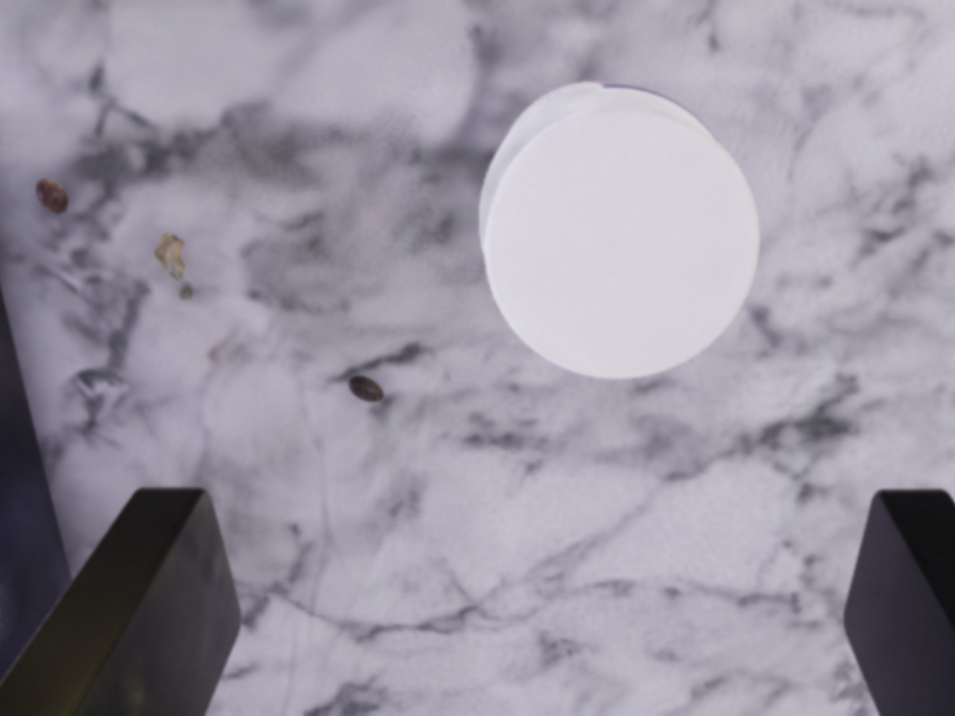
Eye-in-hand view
1. Give me the depth of the surface at (945, 193). In inches, please. Return JSON.
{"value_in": 9.0}
2. Could you work out how far sideways the hand has to go to line up with the surface at (921, 174) in inches? Return JSON. Positive means right.
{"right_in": 4.2}
3. Robot self-check: advance 10 in in gripper direction; still short of the surface at (921, 174)? Return JSON.
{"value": false}
4. Does the surface at (945, 193) lie left or right of the jaws? Return JSON.
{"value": "right"}
